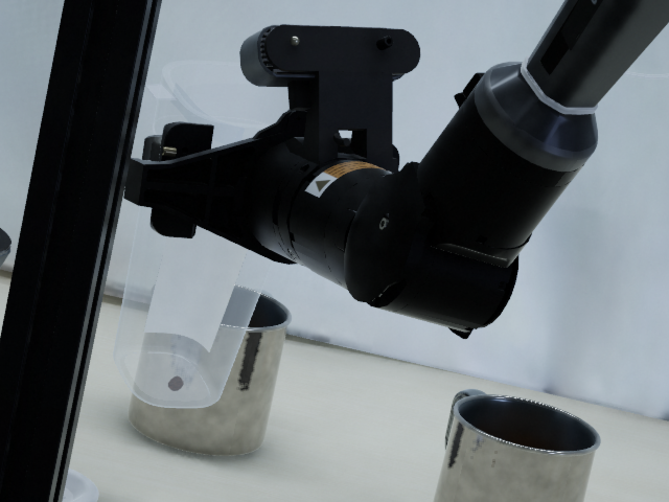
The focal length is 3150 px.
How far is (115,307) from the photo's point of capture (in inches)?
78.34

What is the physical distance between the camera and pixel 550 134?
131.3 cm

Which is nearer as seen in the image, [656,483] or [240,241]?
[240,241]

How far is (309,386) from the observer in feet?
6.312

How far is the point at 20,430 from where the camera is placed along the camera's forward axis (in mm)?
1187

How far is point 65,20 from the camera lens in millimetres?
1140

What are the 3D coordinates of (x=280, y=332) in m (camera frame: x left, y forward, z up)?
(0.030, 1.772, -0.046)

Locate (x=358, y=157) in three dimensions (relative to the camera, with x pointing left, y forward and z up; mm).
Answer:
(-11, 1470, 44)

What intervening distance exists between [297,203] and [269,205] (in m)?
0.028

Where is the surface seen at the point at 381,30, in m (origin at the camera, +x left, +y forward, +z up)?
(-0.022, 1.476, 0.103)

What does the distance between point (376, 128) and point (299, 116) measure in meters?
0.050

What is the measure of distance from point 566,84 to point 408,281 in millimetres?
115

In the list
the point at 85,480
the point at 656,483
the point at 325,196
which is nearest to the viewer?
the point at 325,196

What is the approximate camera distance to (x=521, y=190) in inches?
52.23

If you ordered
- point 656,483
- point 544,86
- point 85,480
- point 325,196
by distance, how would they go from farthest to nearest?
1. point 656,483
2. point 85,480
3. point 325,196
4. point 544,86

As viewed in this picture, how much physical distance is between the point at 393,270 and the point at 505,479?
1.112 ft

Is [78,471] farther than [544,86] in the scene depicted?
Yes

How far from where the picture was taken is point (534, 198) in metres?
1.331

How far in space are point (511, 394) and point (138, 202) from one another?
56.2 centimetres

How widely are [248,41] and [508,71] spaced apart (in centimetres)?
18.1

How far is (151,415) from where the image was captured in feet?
5.816

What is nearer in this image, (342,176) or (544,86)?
(544,86)

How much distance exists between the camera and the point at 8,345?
1.174 m
